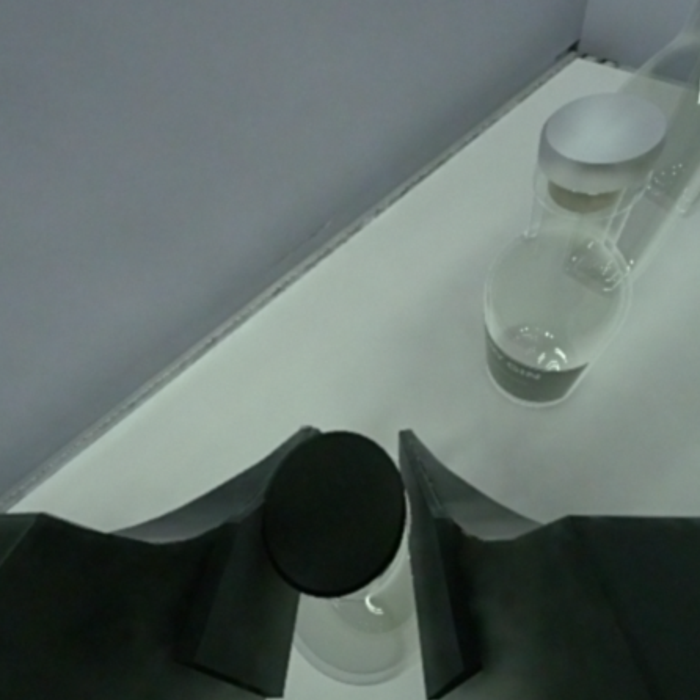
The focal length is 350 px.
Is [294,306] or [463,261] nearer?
[463,261]

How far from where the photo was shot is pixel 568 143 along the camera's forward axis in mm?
98

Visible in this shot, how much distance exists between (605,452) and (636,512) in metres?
0.040

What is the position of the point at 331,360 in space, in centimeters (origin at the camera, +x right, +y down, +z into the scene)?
(-1.6, 0.4, 37.8)

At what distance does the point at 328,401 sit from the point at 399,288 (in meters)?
0.140

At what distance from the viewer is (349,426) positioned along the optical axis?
0.347 metres

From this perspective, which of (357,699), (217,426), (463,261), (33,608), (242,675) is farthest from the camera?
(217,426)

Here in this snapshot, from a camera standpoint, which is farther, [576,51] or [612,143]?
[576,51]

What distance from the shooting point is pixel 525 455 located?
287mm

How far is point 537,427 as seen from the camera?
29.0cm

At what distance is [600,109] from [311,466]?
0.137 m

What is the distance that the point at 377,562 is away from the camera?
70mm

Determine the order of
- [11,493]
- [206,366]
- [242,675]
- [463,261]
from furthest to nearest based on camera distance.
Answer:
[11,493], [206,366], [463,261], [242,675]

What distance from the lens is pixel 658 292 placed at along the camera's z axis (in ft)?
0.941

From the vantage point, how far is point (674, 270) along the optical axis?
287 millimetres

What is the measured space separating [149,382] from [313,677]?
1.152 feet

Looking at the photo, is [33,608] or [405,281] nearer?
[33,608]

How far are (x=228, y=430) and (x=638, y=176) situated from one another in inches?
15.22

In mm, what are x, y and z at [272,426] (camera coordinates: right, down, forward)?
(-74, 69, 376)

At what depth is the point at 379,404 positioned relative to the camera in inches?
13.55

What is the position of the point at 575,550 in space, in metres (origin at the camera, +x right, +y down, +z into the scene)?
(0.017, 0.014, 0.027)

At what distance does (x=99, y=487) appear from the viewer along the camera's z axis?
0.422m

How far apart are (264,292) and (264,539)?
0.422 meters
